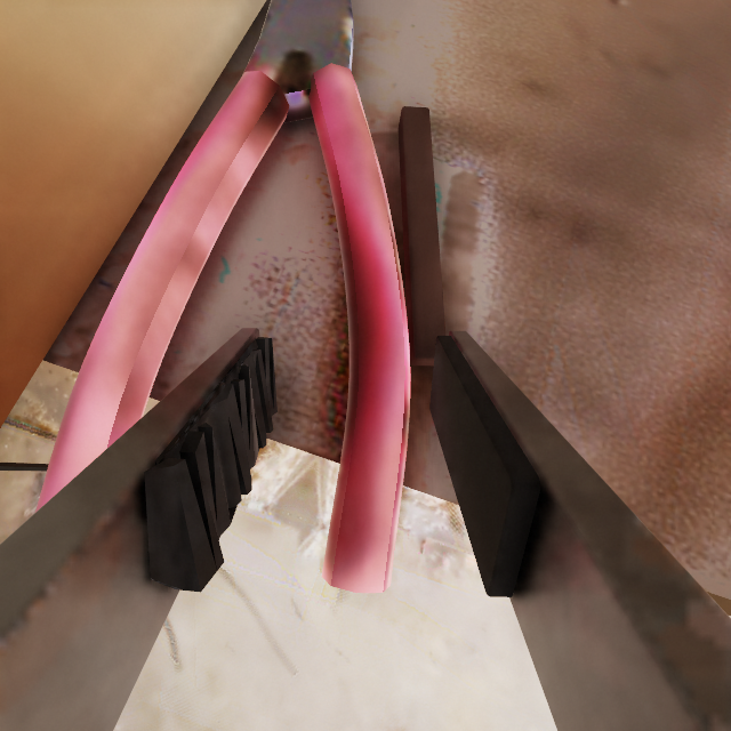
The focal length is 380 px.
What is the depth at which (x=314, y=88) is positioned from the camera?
11.3cm

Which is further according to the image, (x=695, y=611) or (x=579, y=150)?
(x=579, y=150)

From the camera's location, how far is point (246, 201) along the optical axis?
118 millimetres

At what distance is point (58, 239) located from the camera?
0.09 meters

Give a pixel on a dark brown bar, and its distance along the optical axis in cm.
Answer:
[418,207], 11.0 cm

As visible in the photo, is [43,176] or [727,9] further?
[727,9]

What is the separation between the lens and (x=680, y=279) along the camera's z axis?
0.12 metres

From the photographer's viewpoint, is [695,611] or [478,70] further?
[478,70]

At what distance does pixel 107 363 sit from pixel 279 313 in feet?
0.14

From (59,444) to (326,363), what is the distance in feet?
0.21

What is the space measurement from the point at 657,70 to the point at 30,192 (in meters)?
0.21

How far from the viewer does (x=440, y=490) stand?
0.10 metres

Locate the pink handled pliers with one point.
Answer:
[165,270]

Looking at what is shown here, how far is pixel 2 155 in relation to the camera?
0.246ft

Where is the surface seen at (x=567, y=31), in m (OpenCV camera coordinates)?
(0.077, -0.128, 0.144)

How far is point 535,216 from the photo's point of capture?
123mm

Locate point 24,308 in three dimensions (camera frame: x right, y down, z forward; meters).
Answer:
(-0.082, -0.014, 0.091)

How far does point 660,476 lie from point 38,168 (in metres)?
0.17

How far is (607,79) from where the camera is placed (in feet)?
0.46
